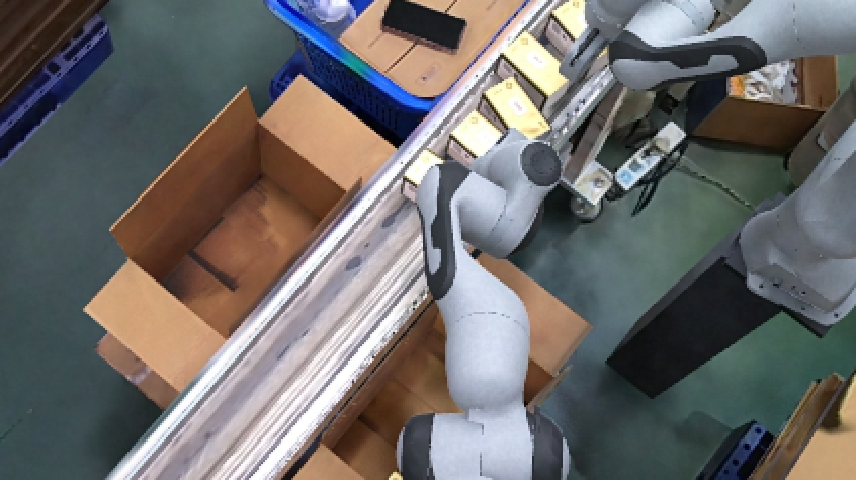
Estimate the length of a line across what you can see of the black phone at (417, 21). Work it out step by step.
Actual span: about 16.8 cm
Endpoints: (384, 10), (463, 37)
Apparent span = sqrt((463 - 384)^2 + (37 - 10)^2) = 83 px
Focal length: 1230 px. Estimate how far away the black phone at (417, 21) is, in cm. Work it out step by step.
Distance from the camera = focal length * actual span / apparent span = 1230 * 16.8 / 83 = 249.0 cm
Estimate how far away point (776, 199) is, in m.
2.165
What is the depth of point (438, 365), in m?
2.410
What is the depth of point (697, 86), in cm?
314.8
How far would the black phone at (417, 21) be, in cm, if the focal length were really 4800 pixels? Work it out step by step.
Distance from the camera = focal length * actual span / apparent span = 4800 * 16.8 / 83 = 971.6 cm
